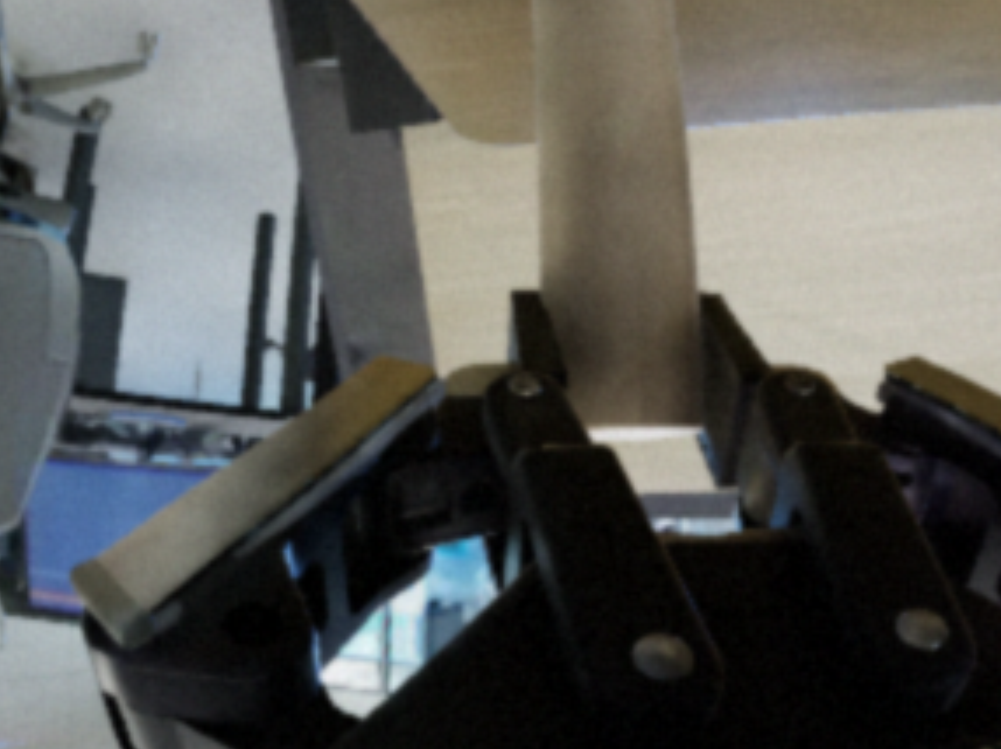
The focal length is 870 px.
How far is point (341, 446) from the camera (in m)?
0.10
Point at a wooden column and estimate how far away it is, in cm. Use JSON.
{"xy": [628, 299], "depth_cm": 14.4}
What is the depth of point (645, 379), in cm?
14.1
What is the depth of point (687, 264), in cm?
15.1
